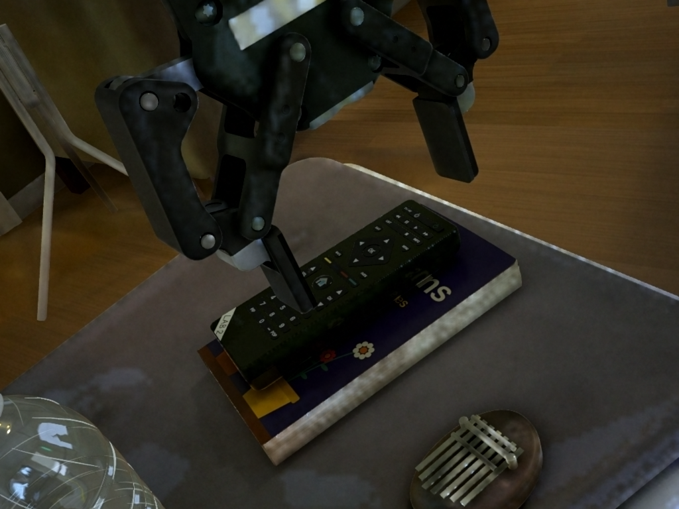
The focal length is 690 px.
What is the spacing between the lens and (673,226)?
3.769 feet

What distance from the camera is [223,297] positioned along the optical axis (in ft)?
1.74

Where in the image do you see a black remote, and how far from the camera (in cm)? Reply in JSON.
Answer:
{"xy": [400, 252], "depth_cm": 42.6}

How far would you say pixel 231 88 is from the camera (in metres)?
0.22

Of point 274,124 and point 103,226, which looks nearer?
point 274,124

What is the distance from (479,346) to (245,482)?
0.16 meters

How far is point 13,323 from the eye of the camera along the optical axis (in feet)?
5.14

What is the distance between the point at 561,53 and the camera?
68.66 inches

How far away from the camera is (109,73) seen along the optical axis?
1.43 m

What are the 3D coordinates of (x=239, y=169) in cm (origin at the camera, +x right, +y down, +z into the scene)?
(-3.6, -3.1, 24.8)

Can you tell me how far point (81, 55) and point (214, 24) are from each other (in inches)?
54.46

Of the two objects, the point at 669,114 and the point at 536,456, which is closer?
the point at 536,456

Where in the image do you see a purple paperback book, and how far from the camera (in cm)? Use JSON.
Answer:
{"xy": [427, 303], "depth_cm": 41.9}

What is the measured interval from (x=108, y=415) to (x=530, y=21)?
1.80 m

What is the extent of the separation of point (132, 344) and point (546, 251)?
0.31 m

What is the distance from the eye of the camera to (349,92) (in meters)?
0.24

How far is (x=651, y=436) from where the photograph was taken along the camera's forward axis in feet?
1.11

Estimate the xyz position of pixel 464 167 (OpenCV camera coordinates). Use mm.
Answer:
(52, -36, 287)

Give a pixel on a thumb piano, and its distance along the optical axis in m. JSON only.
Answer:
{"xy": [507, 445], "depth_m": 0.335}
